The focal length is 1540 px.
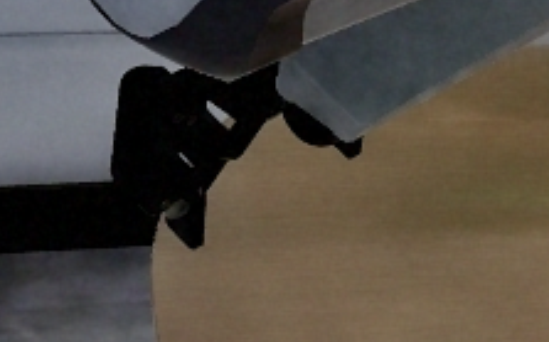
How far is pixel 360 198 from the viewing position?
37.06 inches

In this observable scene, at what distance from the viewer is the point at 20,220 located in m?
1.414

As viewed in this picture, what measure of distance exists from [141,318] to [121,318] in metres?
0.018

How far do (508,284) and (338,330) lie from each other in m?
0.111

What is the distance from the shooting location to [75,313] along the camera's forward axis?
1407mm

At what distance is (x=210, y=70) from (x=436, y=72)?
0.430 feet

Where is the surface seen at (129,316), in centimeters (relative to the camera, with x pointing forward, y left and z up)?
(141.1, 13.3, -13.3)

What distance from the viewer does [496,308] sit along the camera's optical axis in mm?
893

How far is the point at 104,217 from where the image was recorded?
1428 mm

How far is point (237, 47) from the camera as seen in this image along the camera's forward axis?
1.295 ft

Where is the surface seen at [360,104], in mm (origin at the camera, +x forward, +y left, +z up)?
(509, -28, 22)

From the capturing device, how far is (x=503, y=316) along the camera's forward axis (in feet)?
2.918

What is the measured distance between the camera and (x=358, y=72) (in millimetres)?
513

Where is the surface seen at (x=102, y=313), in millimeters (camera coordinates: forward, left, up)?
(1410, 158, -131)

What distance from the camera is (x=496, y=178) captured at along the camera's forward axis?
37.90 inches
